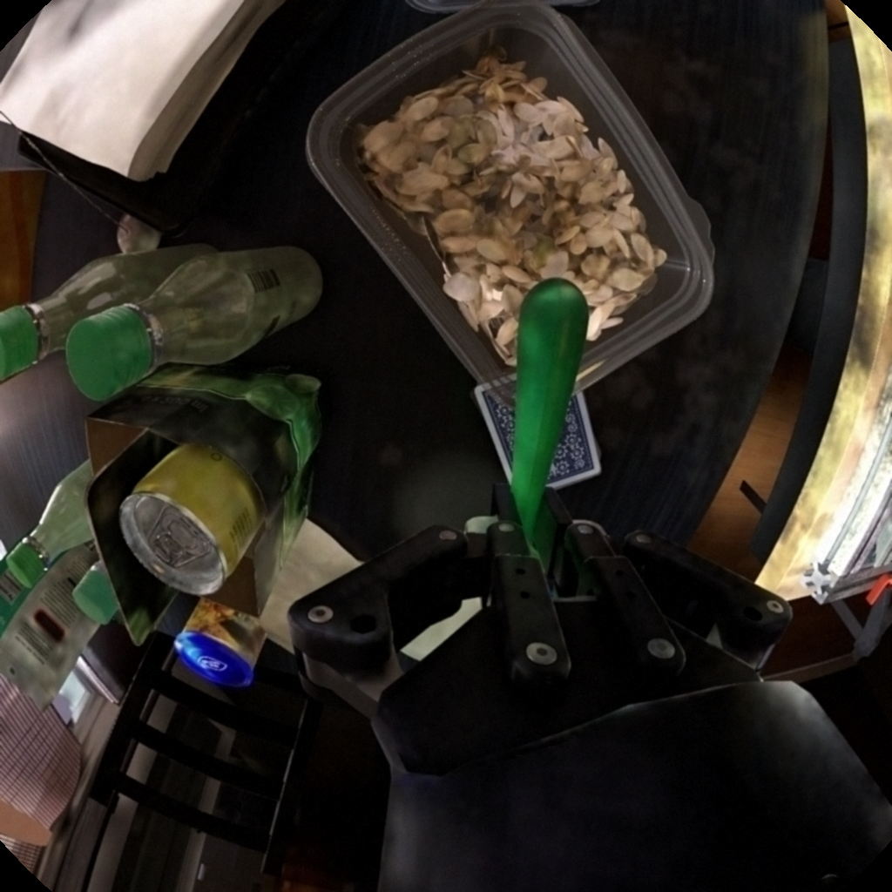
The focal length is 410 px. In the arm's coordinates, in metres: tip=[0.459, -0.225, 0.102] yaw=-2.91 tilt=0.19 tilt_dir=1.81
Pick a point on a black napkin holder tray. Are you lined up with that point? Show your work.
Black napkin holder tray: pixel (216, 133)
Spot straight below the gripper: (500, 413)
Gap right in the picture ≈ -0.168 m
Gap up in the picture ≈ 0.171 m
Picture right, in the arm's axes = (cos(yaw), sin(yaw)) = (cos(-2.91), sin(-2.91)) = (-0.973, -0.230)
Picture up, in the arm's axes = (-sin(yaw), cos(yaw)) = (0.230, -0.973)
Move = gap right × picture right + gap up × picture up = -0.168 × (-0.973, -0.230) + 0.171 × (0.230, -0.973) = (0.203, -0.128) m
New position = tip + move = (0.459, -0.225) + (0.203, -0.128) = (0.662, -0.353) m
Distance to move = √(0.203² + (-0.128)²) = 0.240 m
Lined up (within 0.02 m)? 0.240 ≥ 0.02, so no
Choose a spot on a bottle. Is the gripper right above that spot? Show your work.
Bottle: pixel (284, 291)
Spot straight below the gripper: (500, 413)
Gap right in the picture ≈ -0.113 m
Gap up in the picture ≈ 0.078 m
Picture right, in the arm's axes = (cos(yaw), sin(yaw)) = (cos(-2.91), sin(-2.91)) = (-0.973, -0.230)
Picture up, in the arm's axes = (-sin(yaw), cos(yaw)) = (0.230, -0.973)
Move = gap right × picture right + gap up × picture up = -0.113 × (-0.973, -0.230) + 0.078 × (0.230, -0.973) = (0.128, -0.050) m
New position = tip + move = (0.459, -0.225) + (0.128, -0.050) = (0.587, -0.275) m
Distance to move = √(0.128² + (-0.050)²) = 0.137 m
Lined up (within 0.02 m)? 0.137 ≥ 0.02, so no
